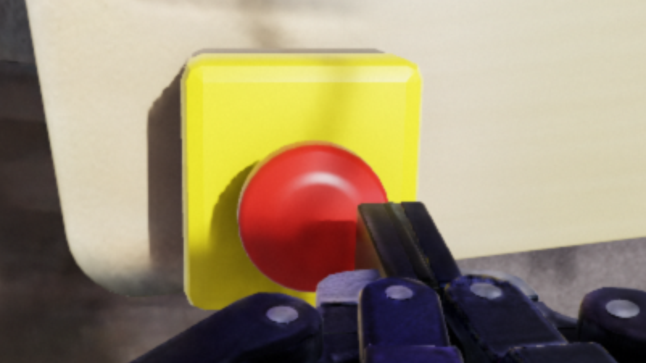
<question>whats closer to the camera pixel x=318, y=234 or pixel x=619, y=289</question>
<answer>Of pixel x=318, y=234 and pixel x=619, y=289, nearest the camera position is pixel x=619, y=289.</answer>
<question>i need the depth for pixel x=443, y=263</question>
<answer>Pixel x=443, y=263 is at a depth of 14.1cm.</answer>
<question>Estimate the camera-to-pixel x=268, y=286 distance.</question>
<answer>From the viewpoint of this photo, pixel x=268, y=286 is 23.7cm away.</answer>
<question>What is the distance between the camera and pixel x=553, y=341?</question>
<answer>Along the camera's viewing axis, pixel x=553, y=341 is 11.5cm out.</answer>
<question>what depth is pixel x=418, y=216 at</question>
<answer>From the lens, pixel x=418, y=216 is about 15.9cm away.</answer>
